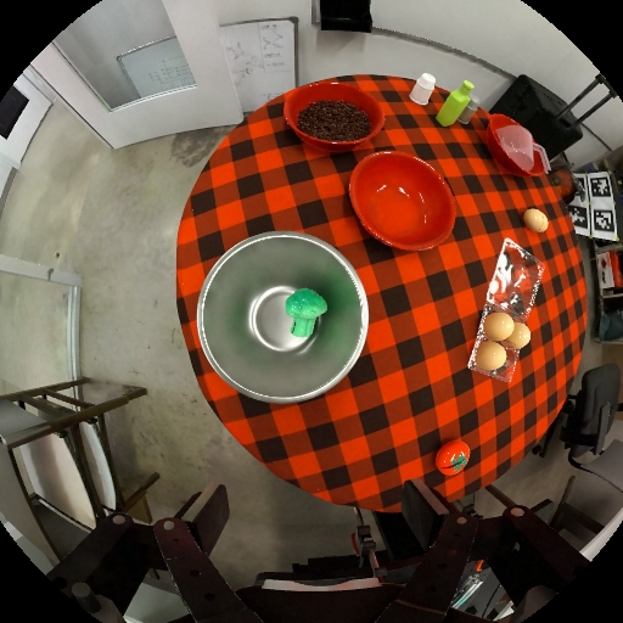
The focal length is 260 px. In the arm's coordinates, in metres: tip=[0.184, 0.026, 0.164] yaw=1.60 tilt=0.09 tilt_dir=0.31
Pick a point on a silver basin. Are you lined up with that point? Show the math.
Silver basin: at (276, 359)
Spot straight below the gripper: (308, 385)
Gap right in the image ≈ -0.043 m
Gap up in the image ≈ 0.037 m
Image right, in the arm's axes = (cos(yaw), sin(yaw)) = (cos(1.60), sin(1.60)) = (-0.029, 1.000)
Image up, in the arm's axes = (-sin(yaw), cos(yaw)) = (-1.000, -0.029)
Move = gap right * image right + gap up * image up = -0.043 * (-0.029, 1.000) + 0.037 * (-1.000, -0.029) = (-0.036, -0.044) m
New position = tip + move = (0.184, 0.026) + (-0.036, -0.044) = (0.148, -0.018) m
Distance to move = sqrt((-0.036)^2 + (-0.044)^2) = 0.057 m
Lined up (within 0.02 m)? 0.057 >= 0.02, so no
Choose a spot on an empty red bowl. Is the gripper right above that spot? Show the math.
Empty red bowl: at (404, 213)
Spot straight below the gripper: (308, 385)
Gap right in the image ≈ 0.151 m
Gap up in the image ≈ 0.259 m
Image right, in the arm's axes = (cos(yaw), sin(yaw)) = (cos(1.60), sin(1.60)) = (-0.029, 1.000)
Image up, in the arm's axes = (-sin(yaw), cos(yaw)) = (-1.000, -0.029)
Move = gap right * image right + gap up * image up = 0.151 * (-0.029, 1.000) + 0.259 * (-1.000, -0.029) = (-0.263, 0.143) m
New position = tip + move = (0.184, 0.026) + (-0.263, 0.143) = (-0.079, 0.169) m
Distance to move = sqrt((-0.263)^2 + 0.143^2) = 0.299 m
Lined up (within 0.02 m)? 0.299 >= 0.02, so no
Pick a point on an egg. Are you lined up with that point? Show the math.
Egg: at (495, 323)
Spot straight below the gripper: (308, 385)
Gap right in the image ≈ 0.274 m
Gap up in the image ≈ 0.085 m
Image right, in the arm's axes = (cos(yaw), sin(yaw)) = (cos(1.60), sin(1.60)) = (-0.029, 1.000)
Image up, in the arm's axes = (-sin(yaw), cos(yaw)) = (-1.000, -0.029)
Move = gap right * image right + gap up * image up = 0.274 * (-0.029, 1.000) + 0.085 * (-1.000, -0.029) = (-0.093, 0.272) m
New position = tip + move = (0.184, 0.026) + (-0.093, 0.272) = (0.091, 0.298) m
Distance to move = sqrt((-0.093)^2 + 0.272^2) = 0.287 m
Lined up (within 0.02 m)? 0.287 >= 0.02, so no
